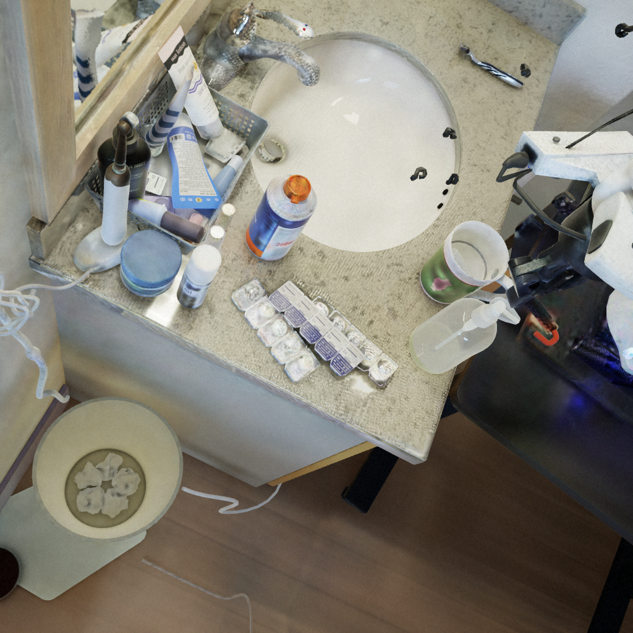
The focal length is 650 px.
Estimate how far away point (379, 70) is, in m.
1.159
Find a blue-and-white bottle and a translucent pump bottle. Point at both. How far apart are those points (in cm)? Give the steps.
Blue-and-white bottle: pixel (284, 229), depth ≈ 80.5 cm
Translucent pump bottle: pixel (442, 352), depth ≈ 85.0 cm
Difference in the image plane ≈ 25.9 cm
Depth difference = 85.0 − 80.5 = 4.5 cm
Distance = √(difference in the image plane² + depth difference²) = √(25.9² + 4.5²) = 26.3 cm
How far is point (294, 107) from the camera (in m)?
1.167
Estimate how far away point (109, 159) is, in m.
0.731
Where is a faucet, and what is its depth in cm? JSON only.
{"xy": [238, 28], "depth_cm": 91.6}
